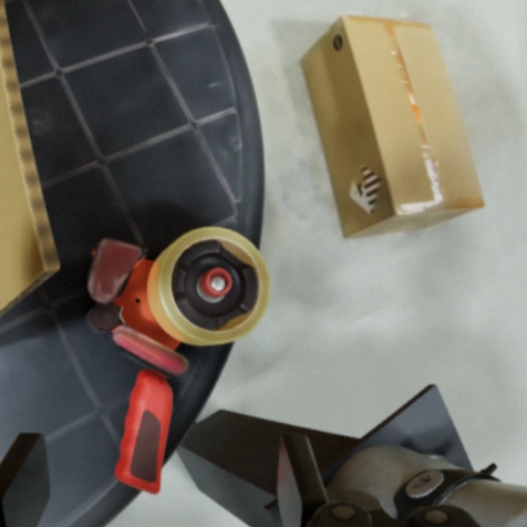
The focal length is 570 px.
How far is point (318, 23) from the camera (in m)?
1.500
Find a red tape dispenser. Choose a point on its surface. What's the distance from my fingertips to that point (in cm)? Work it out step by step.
Where the fingertips would meet: pixel (162, 456), depth ≈ 15.8 cm
Red tape dispenser: pixel (152, 407), depth ≈ 45.3 cm
Forward = object depth - fingertip depth = 45.3 - 15.8 = 29.5 cm
Right of the fingertips ≈ -3.4 cm
Down from the fingertips ≈ 6.7 cm
Distance = sqrt(forward^2 + right^2 + down^2) = sqrt(29.5^2 + (-3.4)^2 + 6.7^2) = 30.4 cm
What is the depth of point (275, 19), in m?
1.458
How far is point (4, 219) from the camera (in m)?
0.155
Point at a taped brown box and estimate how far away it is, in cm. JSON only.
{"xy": [386, 97], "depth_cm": 123.5}
